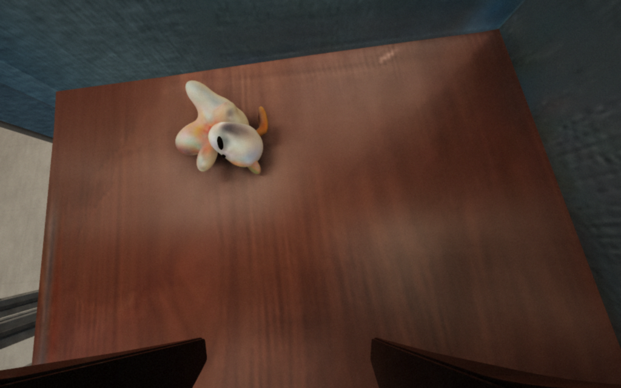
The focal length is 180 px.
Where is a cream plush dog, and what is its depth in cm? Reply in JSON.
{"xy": [202, 139], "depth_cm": 13.0}
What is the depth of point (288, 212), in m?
0.140
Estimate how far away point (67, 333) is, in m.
0.129
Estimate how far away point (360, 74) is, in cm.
15.8
